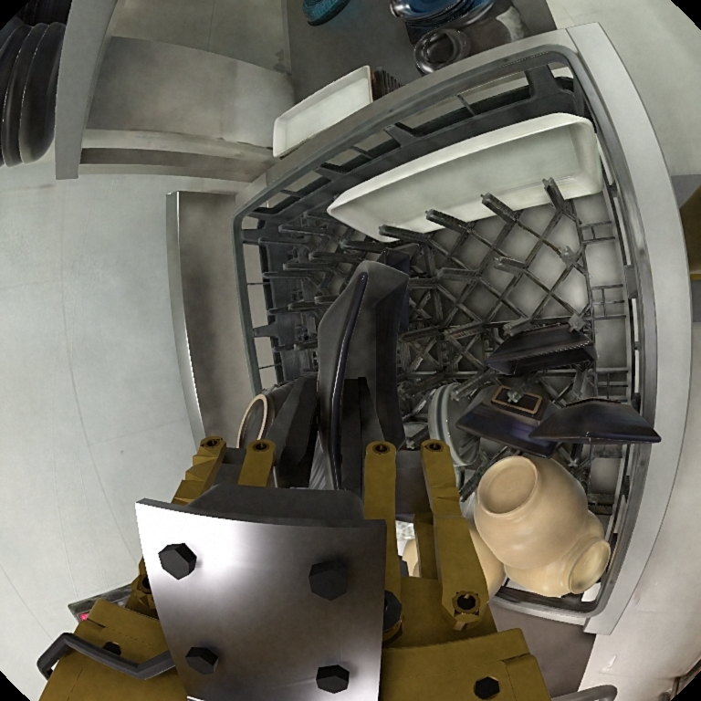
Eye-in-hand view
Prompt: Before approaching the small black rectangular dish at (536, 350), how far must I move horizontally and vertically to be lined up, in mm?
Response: Right: 151 mm and up: 13 mm

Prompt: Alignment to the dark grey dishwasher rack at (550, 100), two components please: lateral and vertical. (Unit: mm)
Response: Right: 191 mm and up: 236 mm

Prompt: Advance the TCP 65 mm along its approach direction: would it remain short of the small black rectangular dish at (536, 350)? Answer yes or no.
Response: No

